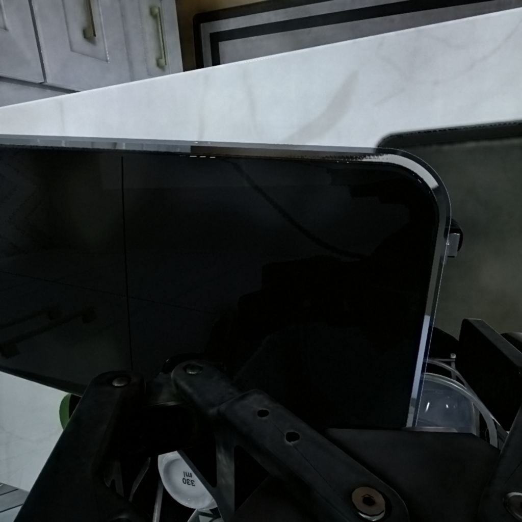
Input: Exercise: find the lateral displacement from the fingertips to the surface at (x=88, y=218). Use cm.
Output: 11.0 cm left
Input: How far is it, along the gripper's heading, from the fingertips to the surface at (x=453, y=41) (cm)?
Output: 21.9 cm
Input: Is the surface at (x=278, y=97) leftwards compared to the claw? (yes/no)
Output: Yes
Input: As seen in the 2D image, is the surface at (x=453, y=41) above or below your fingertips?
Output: Above
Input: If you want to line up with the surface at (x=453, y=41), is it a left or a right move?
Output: Right
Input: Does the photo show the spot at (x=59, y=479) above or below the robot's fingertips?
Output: Below
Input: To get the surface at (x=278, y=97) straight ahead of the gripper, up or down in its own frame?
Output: Up
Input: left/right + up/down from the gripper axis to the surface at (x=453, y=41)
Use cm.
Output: 12.0 cm right, then 15.2 cm up
